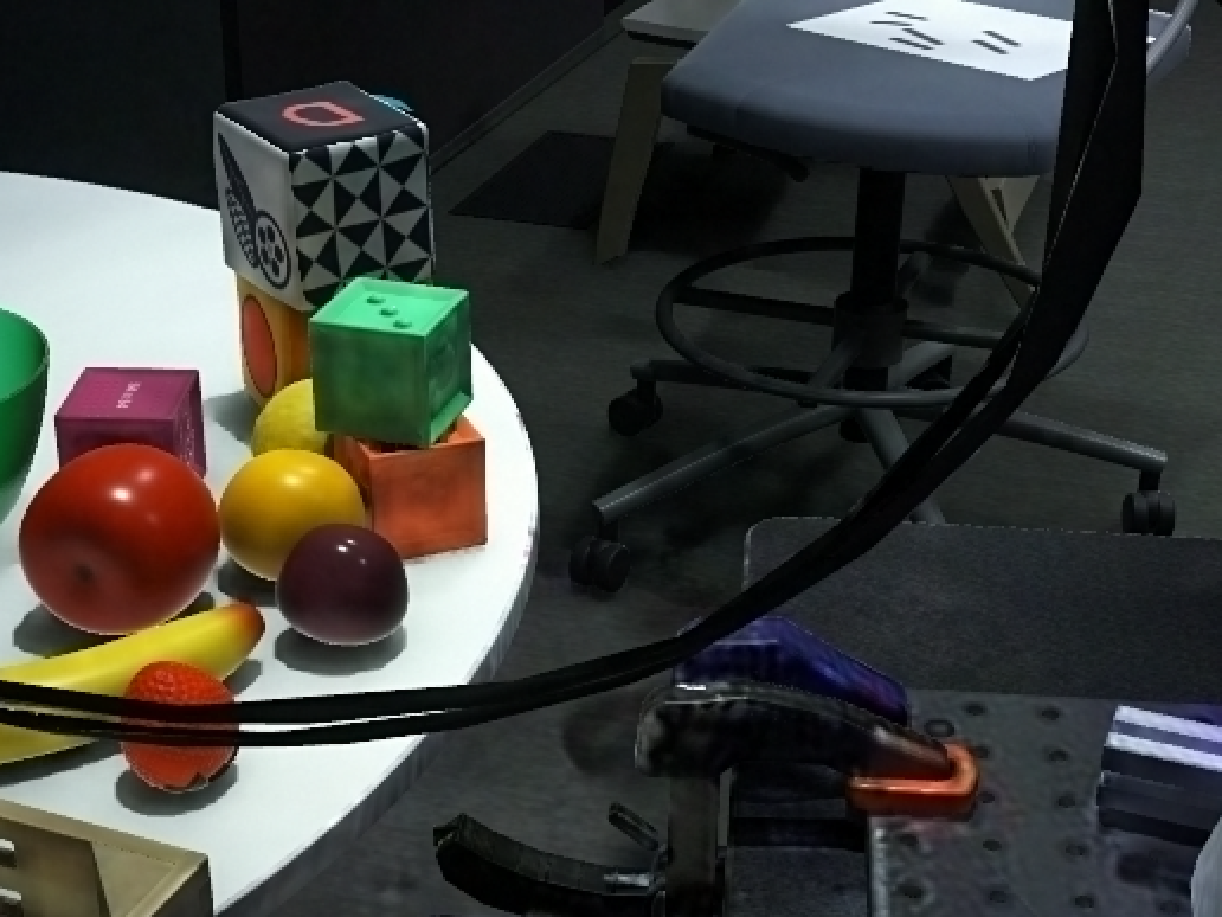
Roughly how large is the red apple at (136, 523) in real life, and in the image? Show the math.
Physical size ~ 8.0 cm
Endpoints: (50, 610), (191, 469)
Size in the image = sqrt((191 - 50)**2 + (610 - 469)**2) = 199 px
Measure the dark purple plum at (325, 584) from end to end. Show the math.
Physical size ~ 5.2 cm
Endpoints: (277, 584), (407, 584)
Size in the image = 407 - 277 = 130 px
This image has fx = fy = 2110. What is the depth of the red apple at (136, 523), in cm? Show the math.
Depth = focal length * physical size / size in the image = 2110 * 8.0 / 199 = 84.8 cm
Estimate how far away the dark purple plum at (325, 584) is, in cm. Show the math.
Depth = focal length * physical size / size in the image = 2110 * 5.2 / 130 = 84.4 cm
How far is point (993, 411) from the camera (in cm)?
36.6
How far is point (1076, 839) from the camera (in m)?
0.652
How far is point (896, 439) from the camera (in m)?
2.403
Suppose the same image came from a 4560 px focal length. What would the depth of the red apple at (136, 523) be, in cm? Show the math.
Depth = focal length * physical size / size in the image = 4560 * 8.0 / 199 = 183.3 cm
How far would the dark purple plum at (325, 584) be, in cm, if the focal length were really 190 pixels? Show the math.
Depth = focal length * physical size / size in the image = 190 * 5.2 / 130 = 7.6 cm
